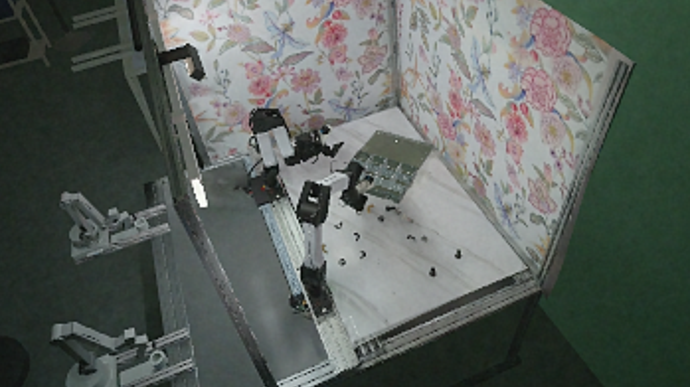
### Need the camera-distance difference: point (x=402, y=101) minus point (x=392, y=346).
0.82 m

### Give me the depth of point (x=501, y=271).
1.88 m

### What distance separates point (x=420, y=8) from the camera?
2.04 m

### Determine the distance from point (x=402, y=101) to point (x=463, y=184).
0.62 m

